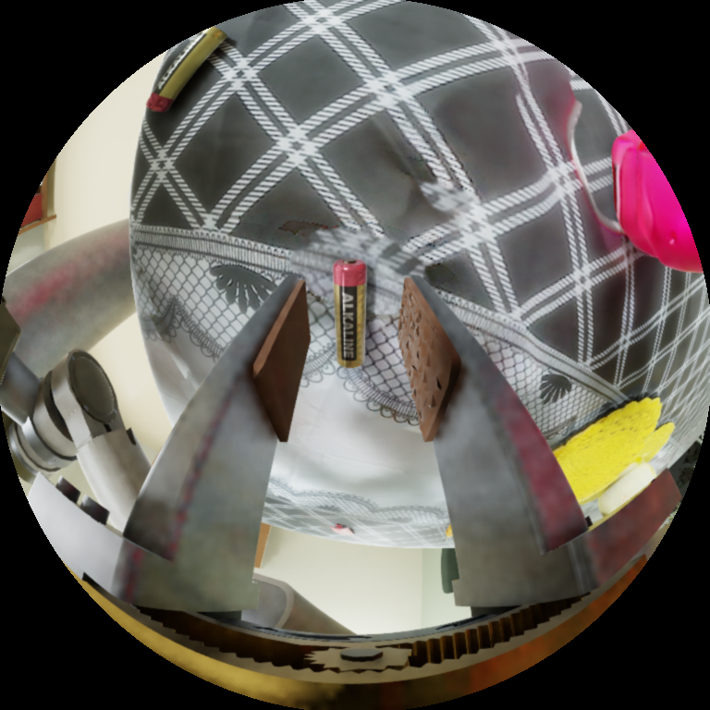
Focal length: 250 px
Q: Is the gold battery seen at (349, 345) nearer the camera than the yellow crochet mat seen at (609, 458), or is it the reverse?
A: the gold battery
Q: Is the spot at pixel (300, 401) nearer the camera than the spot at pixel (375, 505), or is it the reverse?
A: the spot at pixel (300, 401)
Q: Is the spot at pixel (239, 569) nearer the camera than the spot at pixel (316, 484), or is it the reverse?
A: the spot at pixel (239, 569)
